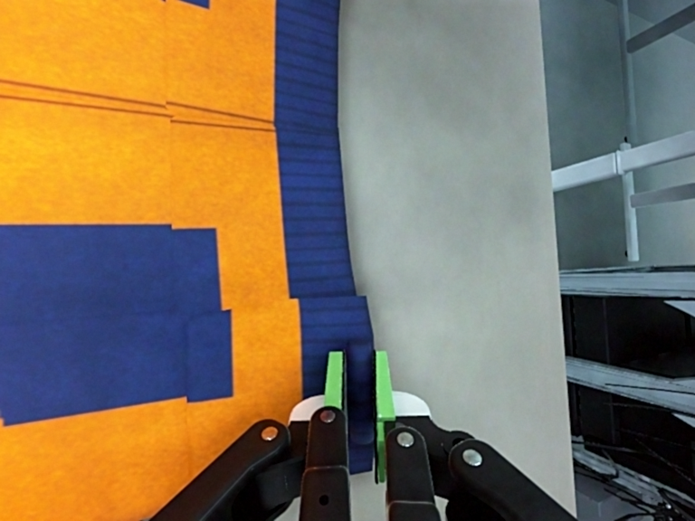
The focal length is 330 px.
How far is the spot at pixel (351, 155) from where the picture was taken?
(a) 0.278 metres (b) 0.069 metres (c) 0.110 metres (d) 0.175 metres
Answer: (d) 0.175 metres
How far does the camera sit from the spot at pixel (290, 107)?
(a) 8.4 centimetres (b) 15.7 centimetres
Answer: (b) 15.7 centimetres
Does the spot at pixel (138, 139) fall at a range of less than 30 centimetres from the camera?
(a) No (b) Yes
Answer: (b) Yes
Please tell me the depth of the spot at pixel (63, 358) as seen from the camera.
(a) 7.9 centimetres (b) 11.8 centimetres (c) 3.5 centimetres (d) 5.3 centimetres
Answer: (b) 11.8 centimetres
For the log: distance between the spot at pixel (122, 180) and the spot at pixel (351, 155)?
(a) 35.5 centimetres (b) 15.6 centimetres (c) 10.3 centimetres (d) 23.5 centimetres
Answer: (c) 10.3 centimetres
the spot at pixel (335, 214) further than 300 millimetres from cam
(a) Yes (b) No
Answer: (b) No
